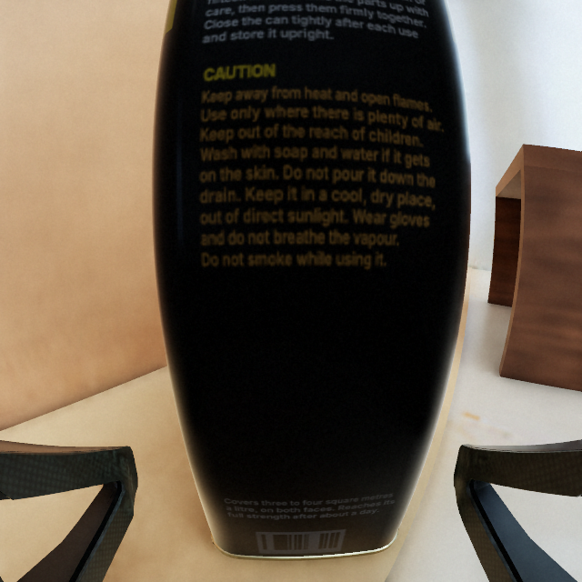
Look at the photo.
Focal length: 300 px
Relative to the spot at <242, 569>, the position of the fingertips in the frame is higher.
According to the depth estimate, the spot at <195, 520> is 11.2 centimetres from the camera.
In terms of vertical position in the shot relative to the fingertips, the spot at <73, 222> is further up.
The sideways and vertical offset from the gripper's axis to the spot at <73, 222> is 16.8 centimetres left and 10.9 centimetres up.
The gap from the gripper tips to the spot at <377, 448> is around 2.6 centimetres.
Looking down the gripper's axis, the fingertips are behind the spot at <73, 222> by 11.2 centimetres.
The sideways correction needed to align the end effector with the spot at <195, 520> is 4.7 centimetres left.
